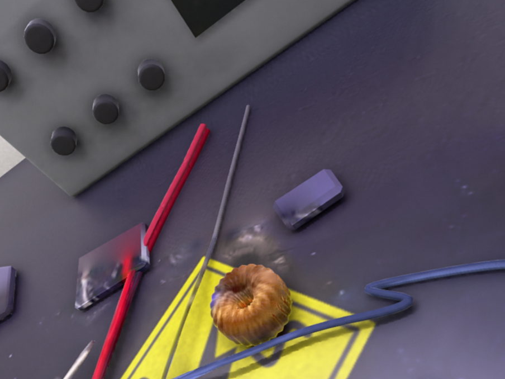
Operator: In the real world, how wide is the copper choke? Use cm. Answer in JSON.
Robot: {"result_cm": 3.1}
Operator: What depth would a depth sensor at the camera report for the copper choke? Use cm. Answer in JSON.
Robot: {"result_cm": 16.0}
